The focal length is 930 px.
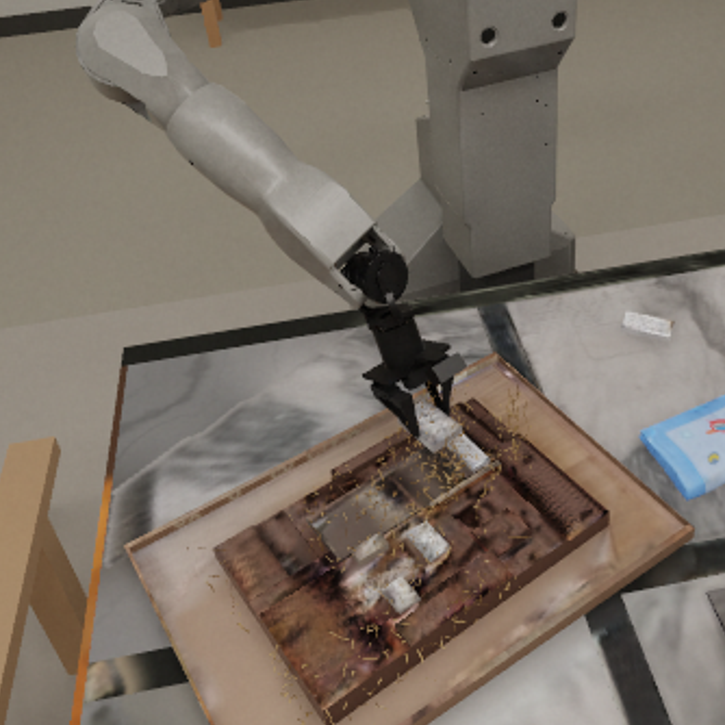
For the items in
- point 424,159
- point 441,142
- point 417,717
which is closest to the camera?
point 417,717

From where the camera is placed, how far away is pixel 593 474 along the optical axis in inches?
51.27

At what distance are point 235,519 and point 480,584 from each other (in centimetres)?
37.0

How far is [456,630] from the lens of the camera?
45.08 inches

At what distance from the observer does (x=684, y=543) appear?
1.21m

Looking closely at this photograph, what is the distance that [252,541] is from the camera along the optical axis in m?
1.26

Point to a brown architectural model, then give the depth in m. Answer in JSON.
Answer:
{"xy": [307, 556], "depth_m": 1.243}

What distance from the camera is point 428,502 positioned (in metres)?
1.26

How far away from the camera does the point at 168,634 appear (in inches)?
46.94

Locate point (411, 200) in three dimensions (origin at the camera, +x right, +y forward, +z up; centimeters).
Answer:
(10.5, 197.2, 34.8)

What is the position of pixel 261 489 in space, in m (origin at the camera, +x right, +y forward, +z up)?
(-0.140, 1.359, -0.176)

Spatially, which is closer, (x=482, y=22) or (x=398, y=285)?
(x=398, y=285)

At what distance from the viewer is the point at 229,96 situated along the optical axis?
3.779ft

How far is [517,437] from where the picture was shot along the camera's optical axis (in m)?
1.33

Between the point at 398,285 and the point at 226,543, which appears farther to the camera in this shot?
the point at 226,543

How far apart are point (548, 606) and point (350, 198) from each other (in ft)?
1.83

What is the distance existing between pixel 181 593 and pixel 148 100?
24.62 inches

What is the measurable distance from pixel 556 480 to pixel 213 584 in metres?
0.47
